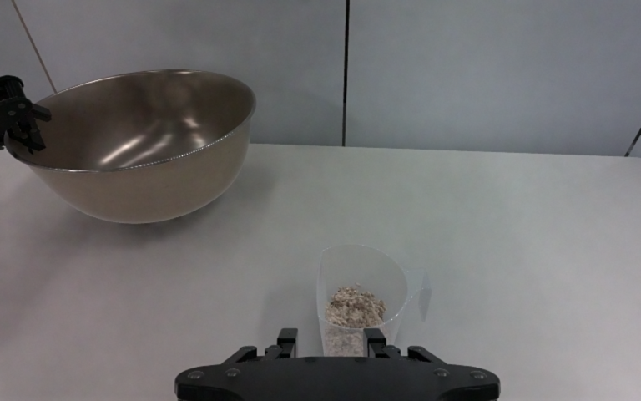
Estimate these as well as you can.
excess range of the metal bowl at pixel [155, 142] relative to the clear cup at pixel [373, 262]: 7.4 in
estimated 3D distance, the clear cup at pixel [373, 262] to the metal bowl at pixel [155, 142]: 12.9 in
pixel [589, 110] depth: 19.0 in
